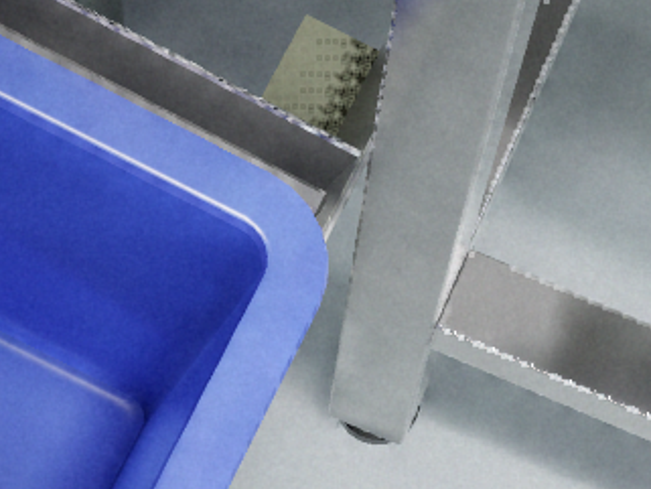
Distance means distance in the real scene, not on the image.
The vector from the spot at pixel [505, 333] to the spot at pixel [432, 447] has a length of 16.8 centimeters.
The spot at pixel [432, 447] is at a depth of 98.8 centimeters.
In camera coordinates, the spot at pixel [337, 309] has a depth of 101.0 centimeters.
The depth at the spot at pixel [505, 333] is 83.1 centimeters.
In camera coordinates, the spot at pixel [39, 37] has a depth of 84.7 centimeters.
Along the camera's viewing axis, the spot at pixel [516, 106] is 86.6 centimeters out.
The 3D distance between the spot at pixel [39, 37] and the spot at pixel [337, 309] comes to 22.4 centimeters.
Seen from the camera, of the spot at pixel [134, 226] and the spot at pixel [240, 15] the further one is the spot at pixel [240, 15].
